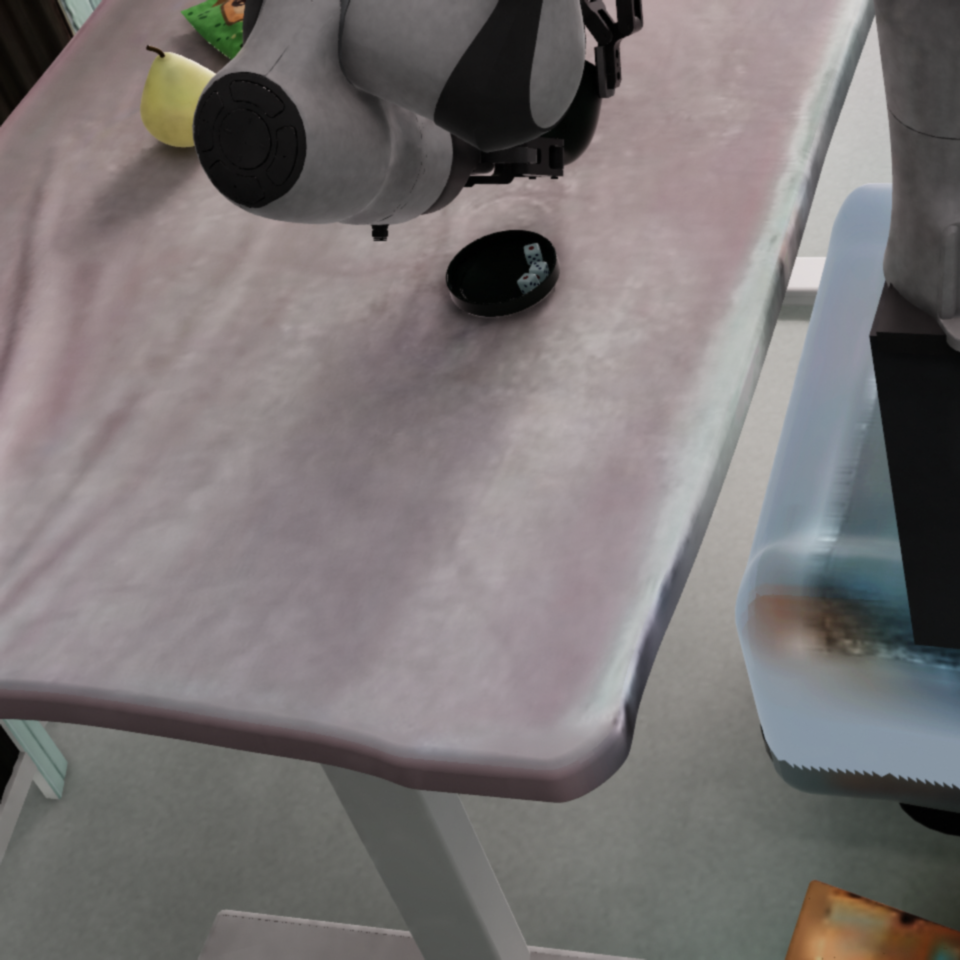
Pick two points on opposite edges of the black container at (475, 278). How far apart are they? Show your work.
Physical size ~ 8.3 cm
Edges: (449, 291), (556, 256)
Size in pixels = sqrt((556 - 449)**2 + (291 - 256)**2) = 113 px
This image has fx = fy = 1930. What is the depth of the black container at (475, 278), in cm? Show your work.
Distance from the camera = focal length * physical size / size in pixels = 1930 * 8.3 / 113 = 141.8 cm
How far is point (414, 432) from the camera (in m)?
1.307
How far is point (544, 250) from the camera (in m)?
1.408
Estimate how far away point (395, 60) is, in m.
1.019
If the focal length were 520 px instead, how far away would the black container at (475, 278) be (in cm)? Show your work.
Distance from the camera = focal length * physical size / size in pixels = 520 * 8.3 / 113 = 38.2 cm
